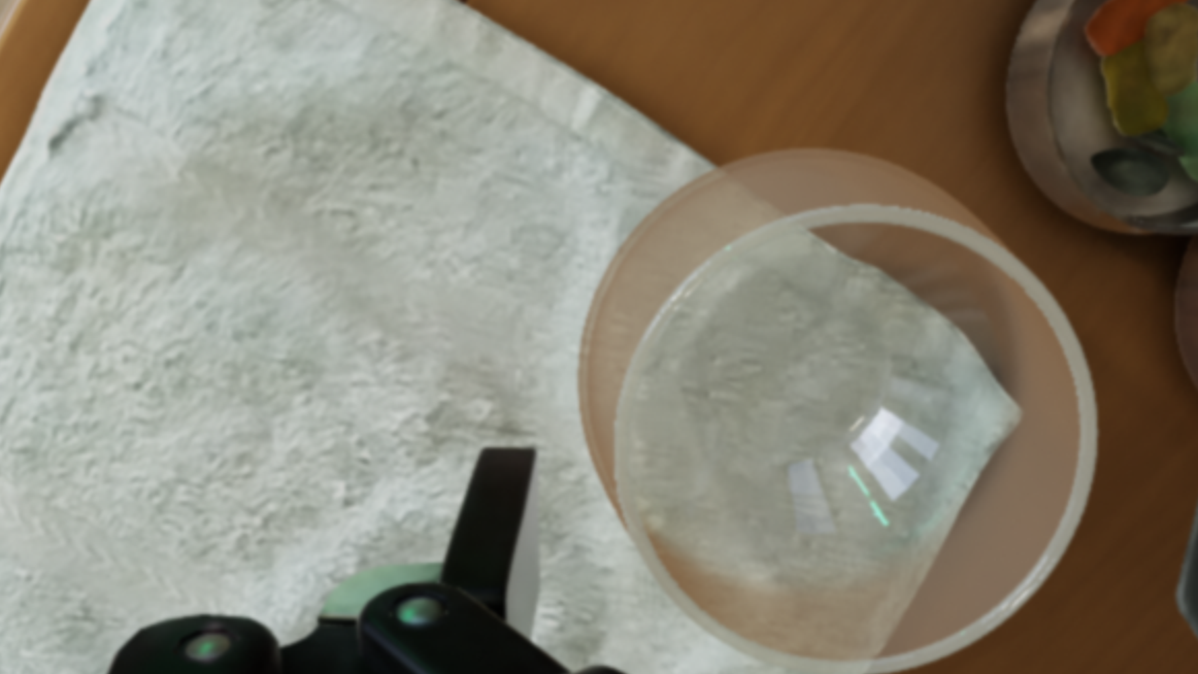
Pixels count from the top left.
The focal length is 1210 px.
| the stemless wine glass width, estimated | 3.6 inches |
